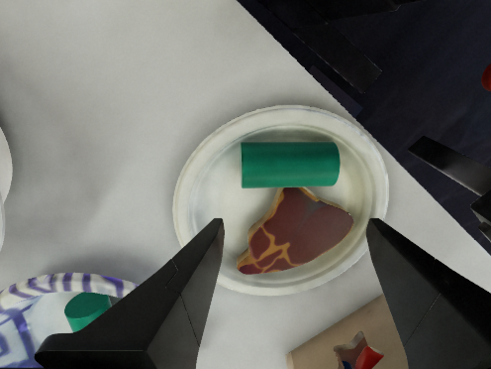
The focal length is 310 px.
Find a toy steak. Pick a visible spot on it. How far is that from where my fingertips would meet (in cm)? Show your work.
Where the fingertips would meet: pixel (295, 223), depth ~ 14.4 cm
Toy steak: pixel (309, 234), depth ~ 22.8 cm
Ahead = object depth - fingertip depth = 22.8 - 14.4 = 8.4 cm
Right of the fingertips ~ 1.7 cm
Down from the fingertips ~ 1.5 cm
Straight-line distance = sqrt(ahead**2 + right**2 + down**2) = sqrt(8.4**2 + 1.7**2 + 1.5**2) = 8.7 cm
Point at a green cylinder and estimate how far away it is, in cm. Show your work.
Pixel: (262, 163)
Edges: (239, 165), (340, 165)
Span in pixels = 340 - 239 = 101 px
True span ~ 6.1 cm
Distance from the camera = focal length * true span / span in pixels = 310 * 6.1 / 101 = 18.7 cm
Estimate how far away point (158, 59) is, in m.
0.175
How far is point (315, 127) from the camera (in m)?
0.189
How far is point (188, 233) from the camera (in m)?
0.212
